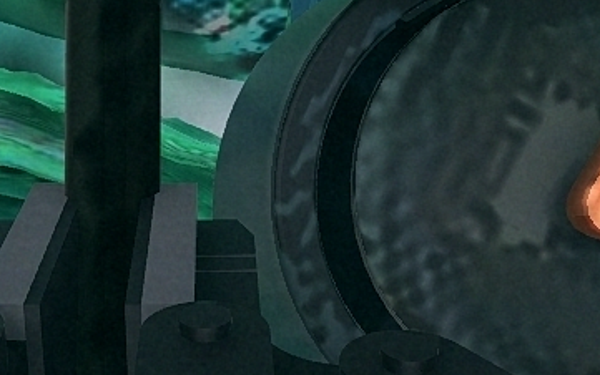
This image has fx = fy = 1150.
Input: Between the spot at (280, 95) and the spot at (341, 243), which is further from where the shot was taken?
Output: the spot at (341, 243)
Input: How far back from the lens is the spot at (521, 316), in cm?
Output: 17.4 centimeters
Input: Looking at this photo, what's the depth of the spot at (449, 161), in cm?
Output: 17.3 centimeters
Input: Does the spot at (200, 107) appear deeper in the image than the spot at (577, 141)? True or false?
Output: true
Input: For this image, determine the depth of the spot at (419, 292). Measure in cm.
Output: 17.1 centimeters
